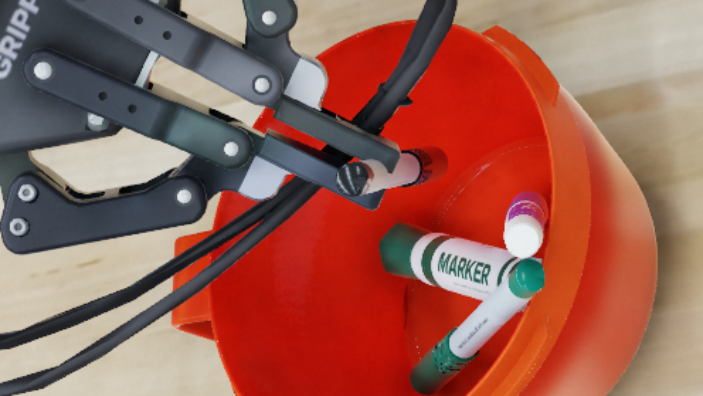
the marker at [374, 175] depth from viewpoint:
909 millimeters.
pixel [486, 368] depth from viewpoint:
1058 millimeters.
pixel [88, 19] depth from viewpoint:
922 millimeters.
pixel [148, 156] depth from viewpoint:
1188 millimeters.
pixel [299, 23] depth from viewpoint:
1156 millimeters.
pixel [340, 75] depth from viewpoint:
1042 millimeters.
